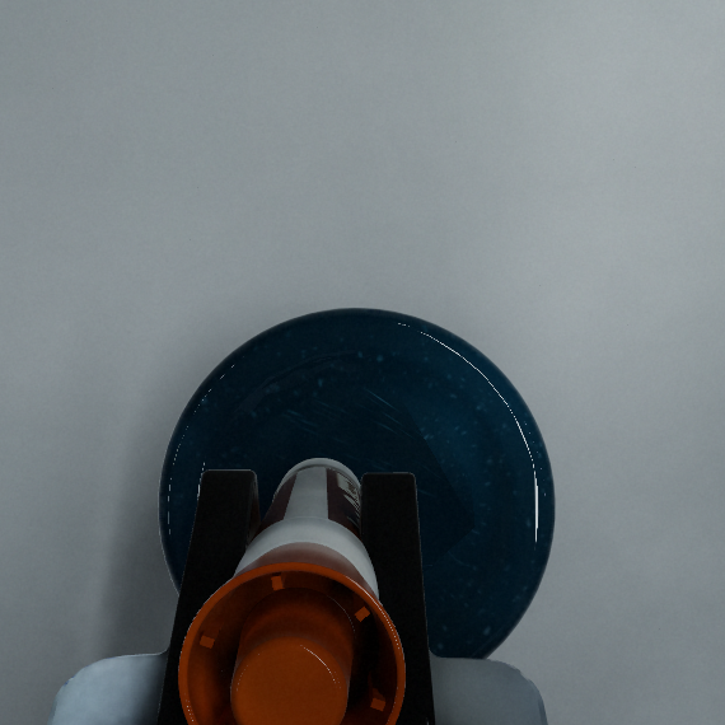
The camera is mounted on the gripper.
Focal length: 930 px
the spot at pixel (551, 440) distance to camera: 31.3 centimeters
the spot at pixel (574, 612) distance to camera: 31.2 centimeters
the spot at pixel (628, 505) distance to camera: 31.2 centimeters
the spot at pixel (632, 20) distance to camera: 31.5 centimeters
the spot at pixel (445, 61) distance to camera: 31.4 centimeters
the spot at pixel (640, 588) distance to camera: 31.2 centimeters
